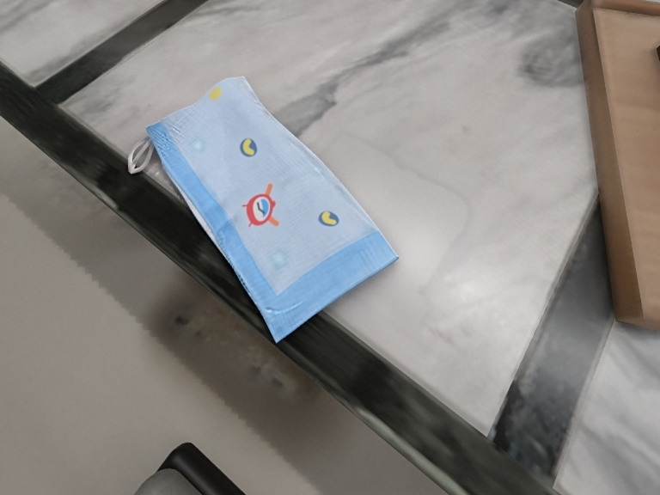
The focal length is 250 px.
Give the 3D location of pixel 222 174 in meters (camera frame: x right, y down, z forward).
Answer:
(-0.106, -0.072, 0.248)

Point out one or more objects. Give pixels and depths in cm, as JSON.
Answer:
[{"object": "light blue towel", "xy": [291, 234], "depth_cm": 22.4}]

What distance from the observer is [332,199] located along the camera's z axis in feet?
0.77

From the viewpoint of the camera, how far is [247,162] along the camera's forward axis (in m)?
0.25

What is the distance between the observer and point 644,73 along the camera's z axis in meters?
0.30

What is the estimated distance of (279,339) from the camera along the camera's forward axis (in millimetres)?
202

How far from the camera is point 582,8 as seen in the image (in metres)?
0.34

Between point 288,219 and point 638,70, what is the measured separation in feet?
1.51

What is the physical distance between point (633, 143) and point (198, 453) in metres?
0.88

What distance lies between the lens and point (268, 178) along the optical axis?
0.24m

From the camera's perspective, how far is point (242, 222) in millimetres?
229

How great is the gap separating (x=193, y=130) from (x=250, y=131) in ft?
0.20

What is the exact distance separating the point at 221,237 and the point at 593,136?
1.358 feet

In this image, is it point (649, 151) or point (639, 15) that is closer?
point (649, 151)

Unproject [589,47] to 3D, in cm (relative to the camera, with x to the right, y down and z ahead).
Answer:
(32.5, -25.0, 31.4)

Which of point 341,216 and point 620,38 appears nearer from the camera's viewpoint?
point 341,216

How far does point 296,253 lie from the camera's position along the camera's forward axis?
0.22 meters

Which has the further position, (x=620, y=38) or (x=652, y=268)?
(x=620, y=38)
